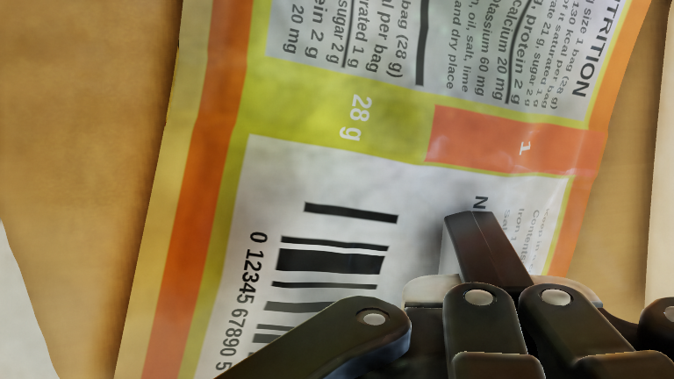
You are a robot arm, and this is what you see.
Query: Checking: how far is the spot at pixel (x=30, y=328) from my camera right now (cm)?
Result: Approximately 9.5 cm
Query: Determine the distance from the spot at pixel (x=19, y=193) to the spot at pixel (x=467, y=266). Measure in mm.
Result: Approximately 82 mm
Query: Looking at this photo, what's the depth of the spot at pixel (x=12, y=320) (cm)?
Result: Approximately 9.3 cm
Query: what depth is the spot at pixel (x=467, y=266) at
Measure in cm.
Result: Approximately 14.0 cm
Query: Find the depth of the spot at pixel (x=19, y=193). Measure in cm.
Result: Approximately 12.8 cm
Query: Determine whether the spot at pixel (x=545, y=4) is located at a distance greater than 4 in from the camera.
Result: Yes
